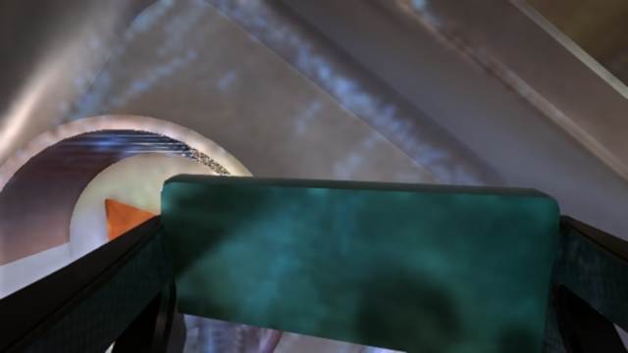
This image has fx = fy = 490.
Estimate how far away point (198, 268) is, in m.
0.08
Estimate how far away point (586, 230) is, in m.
0.08
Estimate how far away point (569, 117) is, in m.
0.16
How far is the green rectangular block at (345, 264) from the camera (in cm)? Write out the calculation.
Real span ≈ 6.4 cm
Endpoints: (171, 258), (551, 273)
Span in pixels = √((551 - 171)² + (273 - 258)²) = 380 px
Distance from the camera = focal length · real span / span in pixels = 490 · 6.4 / 380 = 8.3 cm
